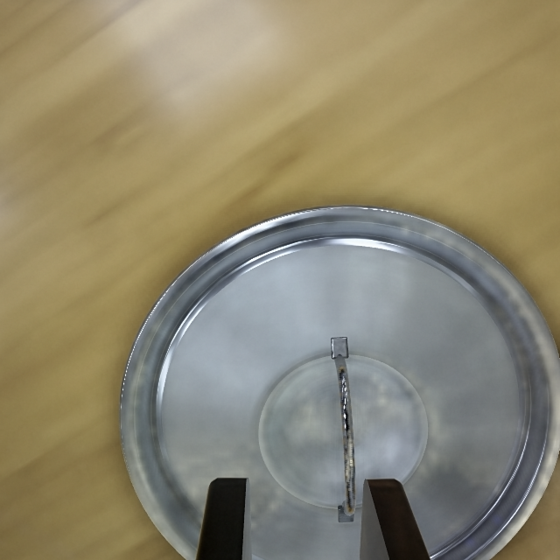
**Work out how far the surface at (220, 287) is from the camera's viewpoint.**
14.1 cm.

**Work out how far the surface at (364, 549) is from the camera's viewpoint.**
9.7 cm.

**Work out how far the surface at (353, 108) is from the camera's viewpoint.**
13.1 cm.

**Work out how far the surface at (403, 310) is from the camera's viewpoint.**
13.8 cm.

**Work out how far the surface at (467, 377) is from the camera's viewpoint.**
14.2 cm.

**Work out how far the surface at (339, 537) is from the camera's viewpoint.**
15.3 cm.

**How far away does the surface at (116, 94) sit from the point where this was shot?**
13.0 cm.

